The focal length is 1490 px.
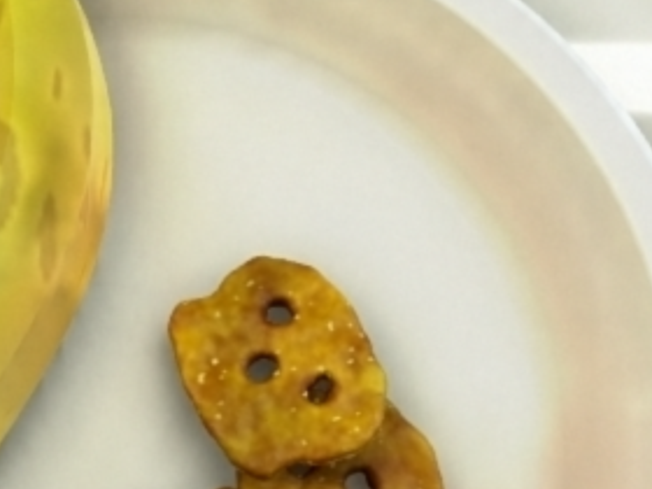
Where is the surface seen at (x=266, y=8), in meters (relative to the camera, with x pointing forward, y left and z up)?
(0.300, 0.012, 0.046)

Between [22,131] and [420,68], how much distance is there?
7.9cm

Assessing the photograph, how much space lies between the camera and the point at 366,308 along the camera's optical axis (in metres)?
0.28

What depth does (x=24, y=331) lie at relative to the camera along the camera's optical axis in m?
0.25

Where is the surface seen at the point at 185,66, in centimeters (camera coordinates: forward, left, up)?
(30.1, 2.8, 3.5)

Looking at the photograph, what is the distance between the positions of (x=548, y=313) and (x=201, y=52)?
87 millimetres

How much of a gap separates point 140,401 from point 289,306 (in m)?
0.03

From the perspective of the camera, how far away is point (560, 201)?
11.01 inches

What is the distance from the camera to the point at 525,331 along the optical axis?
0.915 feet

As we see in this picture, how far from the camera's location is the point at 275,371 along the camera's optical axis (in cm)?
26.8

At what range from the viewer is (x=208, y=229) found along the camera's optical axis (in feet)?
0.94

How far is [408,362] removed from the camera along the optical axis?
0.28 metres

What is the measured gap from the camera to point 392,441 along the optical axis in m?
0.27

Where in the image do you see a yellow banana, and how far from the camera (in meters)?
(24, 98), 0.264 meters

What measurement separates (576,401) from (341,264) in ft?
0.17
